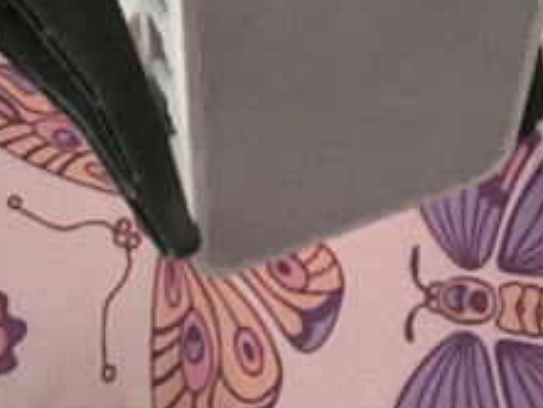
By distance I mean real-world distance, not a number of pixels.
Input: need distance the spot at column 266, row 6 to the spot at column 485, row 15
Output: About 1.7 inches, straight-line.
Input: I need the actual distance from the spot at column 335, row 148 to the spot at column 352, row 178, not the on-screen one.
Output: About 0.4 inches apart.
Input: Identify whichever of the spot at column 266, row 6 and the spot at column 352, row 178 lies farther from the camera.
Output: The spot at column 352, row 178 is farther.
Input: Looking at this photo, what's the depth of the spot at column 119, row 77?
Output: The camera is 8.1 inches from the spot at column 119, row 77.
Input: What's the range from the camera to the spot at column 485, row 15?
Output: It's about 8.1 inches away.
